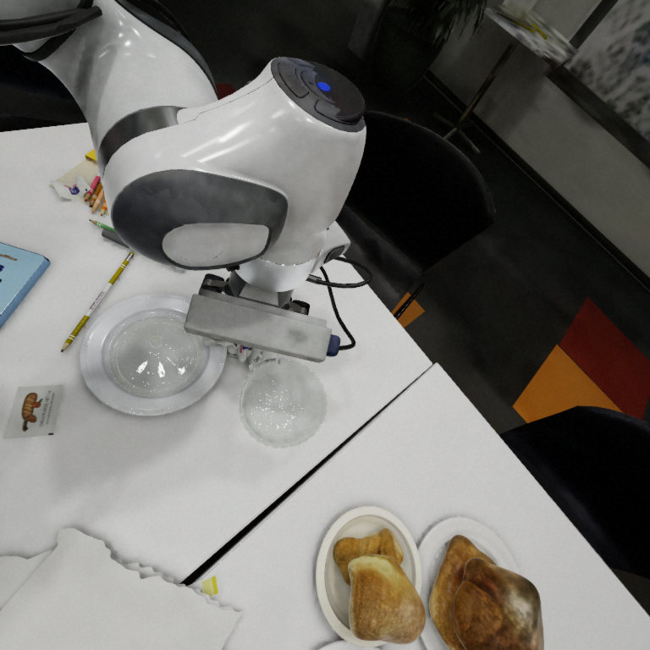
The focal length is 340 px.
- Which one is more in the foreground, the point at [153, 289] or the clear round dishware at [147, 359]?
[A] the point at [153, 289]
[B] the clear round dishware at [147, 359]
- [B] the clear round dishware at [147, 359]
- Depth to the glass bowl at [274, 406], please.
[A] 218.7 centimeters
[B] 106.6 centimeters
[C] 51.9 centimeters
- [C] 51.9 centimeters
- Say whether the point at [244, 300] sits closer to the lens than the white plate at [151, 406] does.
[A] No
[B] Yes
- [B] Yes
- Need depth of the golden bread roll at [375, 612] from the camera.
[A] 330.9 centimeters
[B] 37.9 centimeters
[C] 78.0 centimeters
[D] 160.7 centimeters
- [B] 37.9 centimeters
- I'd like the distance from the camera to the point at [638, 614].
[A] 32.5 centimeters
[B] 56.2 centimeters
- [B] 56.2 centimeters
- What depth does the camera see the small wrapper at [30, 409] at?
[A] 83.2 centimeters
[B] 42.2 centimeters
- [B] 42.2 centimeters
- Kindly provide the distance between the glass bowl at [274, 406] and the small wrapper at [30, 409].
[A] 30.2 centimeters
[B] 19.8 centimeters
- [A] 30.2 centimeters
- What's the spatial distance between the golden bread roll at [375, 612] and the brown bread roll at [488, 590]?
[A] 26.7 centimeters
[B] 15.3 centimeters
[C] 5.0 centimeters
[D] 8.7 centimeters
- [B] 15.3 centimeters
